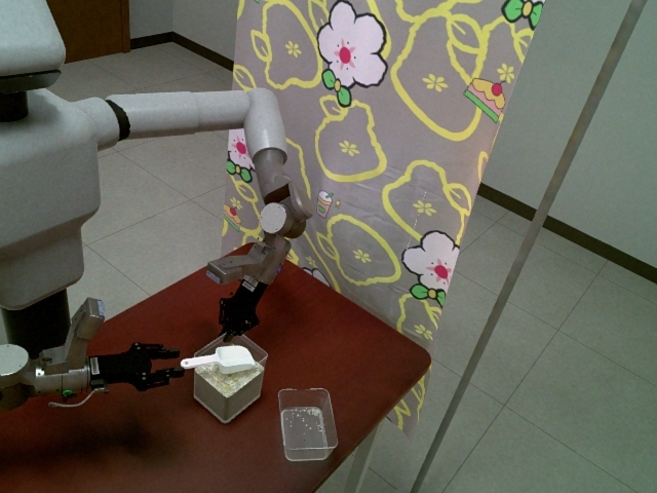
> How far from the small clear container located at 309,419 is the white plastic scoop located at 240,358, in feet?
0.6 feet
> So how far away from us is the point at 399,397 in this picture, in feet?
4.3 feet
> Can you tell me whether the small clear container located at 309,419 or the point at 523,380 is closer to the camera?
The small clear container located at 309,419
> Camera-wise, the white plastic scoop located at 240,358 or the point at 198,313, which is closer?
The white plastic scoop located at 240,358
